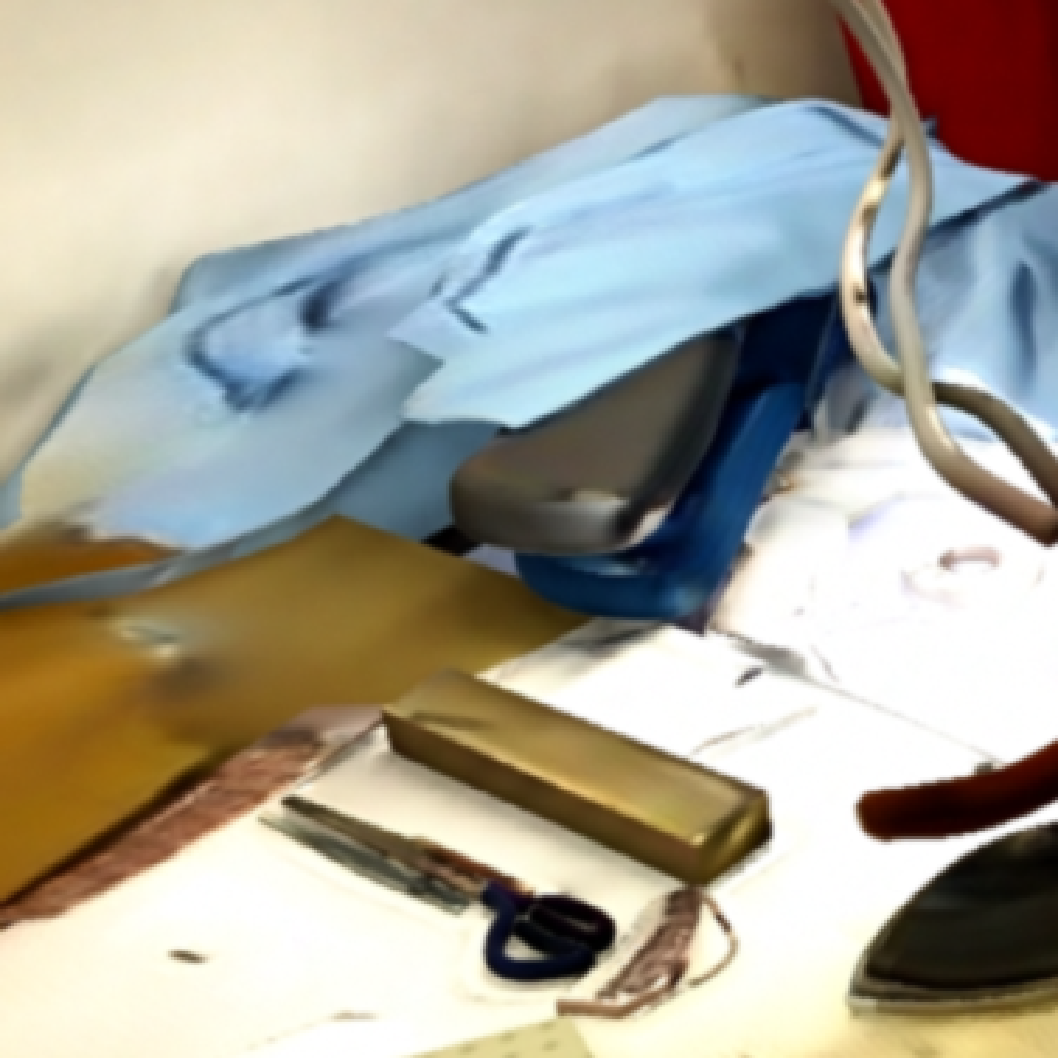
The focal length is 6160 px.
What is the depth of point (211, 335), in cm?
412.7
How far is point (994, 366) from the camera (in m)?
4.14
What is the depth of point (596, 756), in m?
3.66
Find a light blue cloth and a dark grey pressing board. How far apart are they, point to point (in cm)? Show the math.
Light blue cloth: pixel (557, 315), depth ~ 399.3 cm
Dark grey pressing board: pixel (593, 517), depth ~ 377.8 cm
Offset in the image plane ~ 14.1 cm
Depth offset = 399.3 - 377.8 = 21.5 cm
Straight-line distance = sqrt(offset in the image plane**2 + depth offset**2) = sqrt(14.1**2 + 21.5**2) = 25.7 cm
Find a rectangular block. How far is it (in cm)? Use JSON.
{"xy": [702, 818], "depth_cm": 359.0}
